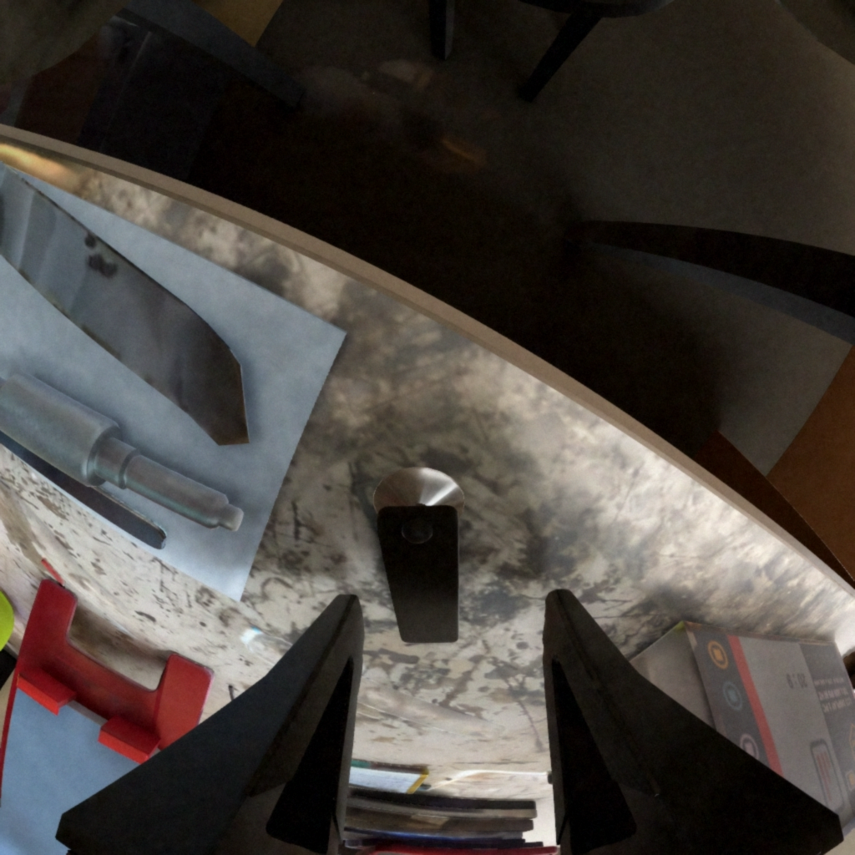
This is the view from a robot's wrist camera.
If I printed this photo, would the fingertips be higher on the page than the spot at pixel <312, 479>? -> No.
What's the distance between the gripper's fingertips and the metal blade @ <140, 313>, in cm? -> Distance is 9.6 cm.
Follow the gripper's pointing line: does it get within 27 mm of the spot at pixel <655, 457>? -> no
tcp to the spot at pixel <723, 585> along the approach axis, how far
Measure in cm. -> The spot at pixel <723, 585>: 1.2 cm.
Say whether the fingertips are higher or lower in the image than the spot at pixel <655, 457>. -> The fingertips are lower in the image.
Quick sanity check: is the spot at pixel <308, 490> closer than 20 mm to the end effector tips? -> no
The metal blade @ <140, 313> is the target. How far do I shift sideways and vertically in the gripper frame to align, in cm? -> Go 6.4 cm left and 7.1 cm up.
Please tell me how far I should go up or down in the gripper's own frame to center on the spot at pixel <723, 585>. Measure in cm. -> It's 1.4 cm down in the gripper's frame.
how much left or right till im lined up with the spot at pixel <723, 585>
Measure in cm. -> Just about 9.2 cm right.
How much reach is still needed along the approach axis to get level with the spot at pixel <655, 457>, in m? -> About 0.011 m, forward only.
